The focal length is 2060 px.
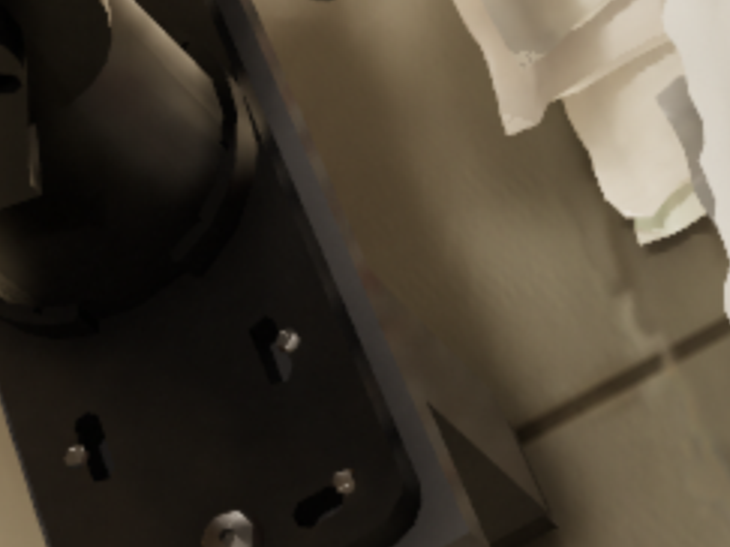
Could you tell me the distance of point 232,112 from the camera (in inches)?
16.73

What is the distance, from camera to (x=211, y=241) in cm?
41.9

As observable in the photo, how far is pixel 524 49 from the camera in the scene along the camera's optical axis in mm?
547

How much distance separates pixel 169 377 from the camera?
1.366ft

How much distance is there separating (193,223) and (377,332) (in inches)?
1.66

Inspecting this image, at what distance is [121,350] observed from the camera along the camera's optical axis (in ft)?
1.389

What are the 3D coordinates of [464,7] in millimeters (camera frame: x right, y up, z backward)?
(29, 77, -597)

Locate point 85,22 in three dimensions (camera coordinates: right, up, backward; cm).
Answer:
(-4.4, 4.0, -33.4)

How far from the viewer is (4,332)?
1.431 feet

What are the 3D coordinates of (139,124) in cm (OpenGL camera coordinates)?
(-4.2, 2.8, -39.5)

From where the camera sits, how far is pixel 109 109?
1.267ft

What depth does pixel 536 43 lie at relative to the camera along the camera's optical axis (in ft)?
1.789

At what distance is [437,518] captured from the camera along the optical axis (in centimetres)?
39.3
